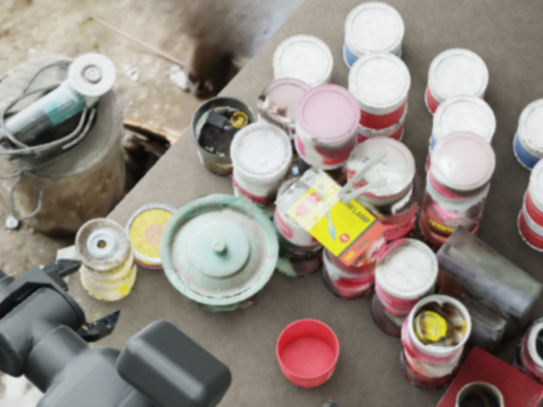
pixel (145, 378) observed depth - 10.2ft
the grey case at pixel (520, 293) observed depth - 12.3ft
the container at pixel (419, 367) observed depth - 12.4ft
pixel (20, 257) observed depth - 15.4ft
pixel (393, 164) observed depth - 12.3ft
pixel (307, 159) observed depth - 12.4ft
camera range to pixel (230, 125) - 13.1ft
